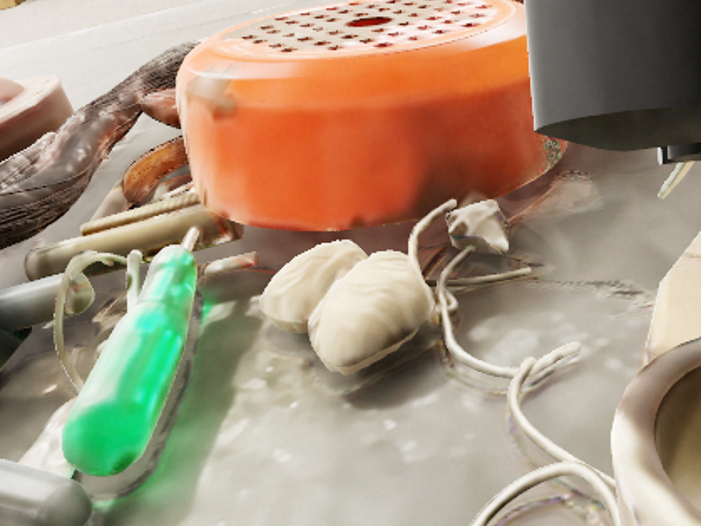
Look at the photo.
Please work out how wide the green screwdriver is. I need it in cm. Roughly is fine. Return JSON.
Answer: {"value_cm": 2}
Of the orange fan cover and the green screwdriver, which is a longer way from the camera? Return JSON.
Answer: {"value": "orange fan cover"}
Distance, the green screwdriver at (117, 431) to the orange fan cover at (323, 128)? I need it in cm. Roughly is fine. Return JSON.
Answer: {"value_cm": 11}
